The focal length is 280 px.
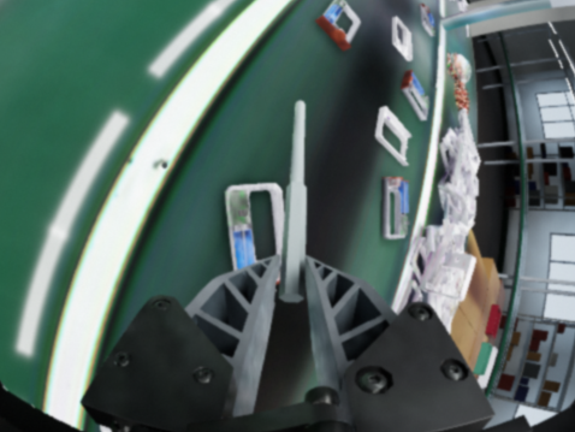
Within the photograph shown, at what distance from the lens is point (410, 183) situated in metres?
0.486

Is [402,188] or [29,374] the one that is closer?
[29,374]

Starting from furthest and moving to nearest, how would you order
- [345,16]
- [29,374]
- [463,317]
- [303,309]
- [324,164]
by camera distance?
[463,317]
[345,16]
[324,164]
[303,309]
[29,374]

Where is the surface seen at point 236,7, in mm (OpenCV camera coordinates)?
(-60, -243, 260)

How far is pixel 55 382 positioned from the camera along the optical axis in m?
0.148

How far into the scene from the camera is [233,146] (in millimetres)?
267

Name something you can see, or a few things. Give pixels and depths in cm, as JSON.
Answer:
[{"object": "white conveyor rail", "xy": [98, 301], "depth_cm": 18.3}]

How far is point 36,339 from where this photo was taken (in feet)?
0.474

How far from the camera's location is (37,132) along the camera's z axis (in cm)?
15.2

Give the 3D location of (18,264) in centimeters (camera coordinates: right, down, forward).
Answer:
(-20.8, 3.2, 14.2)

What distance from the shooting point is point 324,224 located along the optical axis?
0.342 m

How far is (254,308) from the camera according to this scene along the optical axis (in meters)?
0.066

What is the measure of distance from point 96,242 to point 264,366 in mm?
220

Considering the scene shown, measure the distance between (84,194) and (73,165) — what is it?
0.025 m

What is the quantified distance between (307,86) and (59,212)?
0.303 meters

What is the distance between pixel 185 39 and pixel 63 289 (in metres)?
0.251

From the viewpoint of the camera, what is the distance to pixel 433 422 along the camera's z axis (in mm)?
28

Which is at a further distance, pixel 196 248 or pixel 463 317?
pixel 463 317
